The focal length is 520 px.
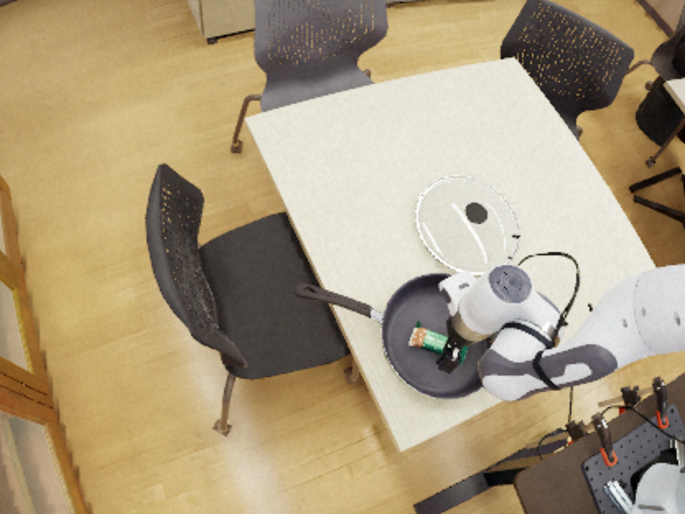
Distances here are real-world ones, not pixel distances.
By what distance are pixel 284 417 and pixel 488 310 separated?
3.555 feet

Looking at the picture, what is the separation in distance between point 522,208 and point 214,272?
2.813ft

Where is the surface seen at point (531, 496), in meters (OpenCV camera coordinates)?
(0.365, 0.448, 0.871)

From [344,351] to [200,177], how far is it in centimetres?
105.1

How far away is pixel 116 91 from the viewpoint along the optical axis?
7.042ft

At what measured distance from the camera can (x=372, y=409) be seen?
1.734 m

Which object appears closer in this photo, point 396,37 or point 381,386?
point 381,386

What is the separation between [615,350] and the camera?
1.971 ft

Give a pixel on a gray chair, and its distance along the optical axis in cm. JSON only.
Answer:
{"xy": [285, 76], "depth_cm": 170.3}

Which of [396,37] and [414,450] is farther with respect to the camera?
[396,37]

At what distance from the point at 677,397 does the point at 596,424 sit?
28.5 centimetres

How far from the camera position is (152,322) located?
1.746 m

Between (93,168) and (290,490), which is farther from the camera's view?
(93,168)

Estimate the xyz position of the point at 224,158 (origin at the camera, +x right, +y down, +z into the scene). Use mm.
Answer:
(-477, -405, 2064)

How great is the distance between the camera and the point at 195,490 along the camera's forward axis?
1533mm

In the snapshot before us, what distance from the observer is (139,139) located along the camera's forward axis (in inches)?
80.82

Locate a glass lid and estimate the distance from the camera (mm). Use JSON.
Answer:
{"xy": [448, 226], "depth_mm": 1210}

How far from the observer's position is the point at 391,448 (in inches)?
66.34

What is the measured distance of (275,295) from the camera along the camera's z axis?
1424 millimetres
